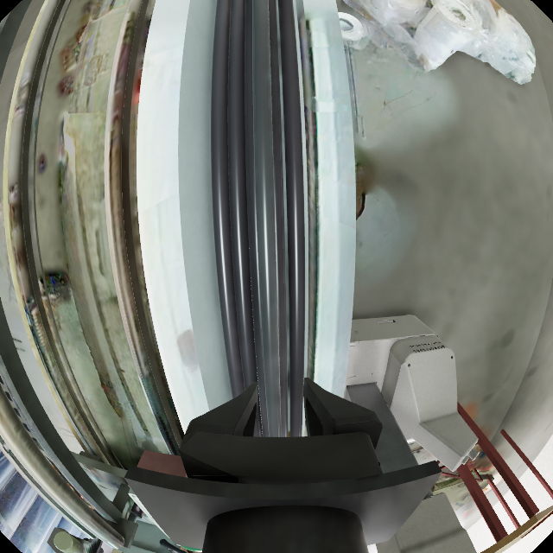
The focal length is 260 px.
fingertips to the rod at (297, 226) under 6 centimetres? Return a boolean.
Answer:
False
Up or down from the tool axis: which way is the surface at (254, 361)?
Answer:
Down
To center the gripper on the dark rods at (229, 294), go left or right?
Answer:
Left
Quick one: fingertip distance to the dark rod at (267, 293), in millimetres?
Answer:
78 millimetres
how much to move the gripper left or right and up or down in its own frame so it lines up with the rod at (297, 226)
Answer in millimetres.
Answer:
14 millimetres to the right / 102 millimetres up
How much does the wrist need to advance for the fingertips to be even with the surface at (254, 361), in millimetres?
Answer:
79 millimetres
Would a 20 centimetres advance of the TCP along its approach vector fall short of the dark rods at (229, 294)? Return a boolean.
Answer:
False
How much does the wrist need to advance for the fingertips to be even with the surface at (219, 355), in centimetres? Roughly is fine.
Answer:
7 centimetres
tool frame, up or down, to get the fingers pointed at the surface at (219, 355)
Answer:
Down
